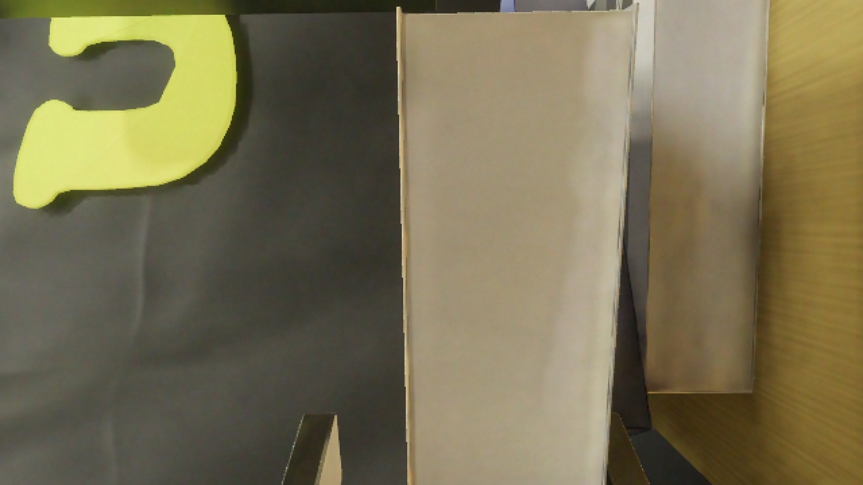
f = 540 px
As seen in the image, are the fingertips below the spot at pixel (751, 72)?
yes
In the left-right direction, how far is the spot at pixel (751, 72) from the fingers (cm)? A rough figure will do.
10 centimetres to the right
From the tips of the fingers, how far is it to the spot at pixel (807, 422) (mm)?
104 millimetres
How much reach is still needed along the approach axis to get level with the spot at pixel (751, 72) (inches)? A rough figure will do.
3 inches
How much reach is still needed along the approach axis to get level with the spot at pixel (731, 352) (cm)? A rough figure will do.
4 centimetres
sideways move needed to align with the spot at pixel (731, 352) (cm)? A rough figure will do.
10 centimetres to the right
